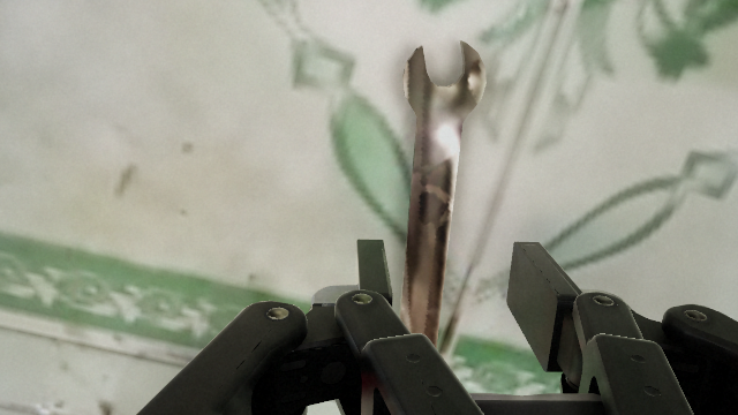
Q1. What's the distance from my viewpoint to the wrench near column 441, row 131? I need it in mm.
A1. About 186mm

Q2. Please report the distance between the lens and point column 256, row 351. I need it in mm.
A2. About 104mm

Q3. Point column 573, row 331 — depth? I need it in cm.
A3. About 12.8cm

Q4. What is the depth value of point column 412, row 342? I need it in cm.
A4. About 9.9cm

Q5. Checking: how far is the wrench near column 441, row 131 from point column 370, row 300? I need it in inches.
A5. About 3.3in

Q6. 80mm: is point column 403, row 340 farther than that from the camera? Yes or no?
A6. Yes

